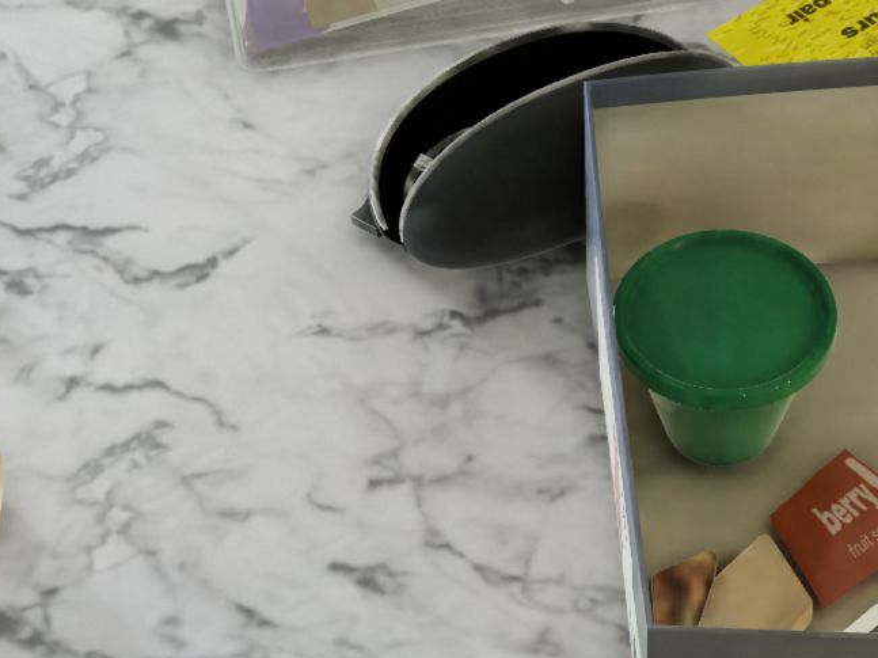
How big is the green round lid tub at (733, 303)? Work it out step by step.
Real span: about 8.4 cm
Edge pixels: (658, 413), (780, 241)
Apparent span = sqrt((780 - 658)^2 + (413 - 241)^2) = 211 px
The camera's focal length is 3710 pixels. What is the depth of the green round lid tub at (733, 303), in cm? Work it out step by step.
Distance from the camera = focal length * real span / apparent span = 3710 * 8.4 / 211 = 147.7 cm
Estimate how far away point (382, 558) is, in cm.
146.8
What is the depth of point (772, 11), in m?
1.65
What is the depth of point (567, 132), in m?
1.50
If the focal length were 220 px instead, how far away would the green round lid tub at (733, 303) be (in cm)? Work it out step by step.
Distance from the camera = focal length * real span / apparent span = 220 * 8.4 / 211 = 8.8 cm
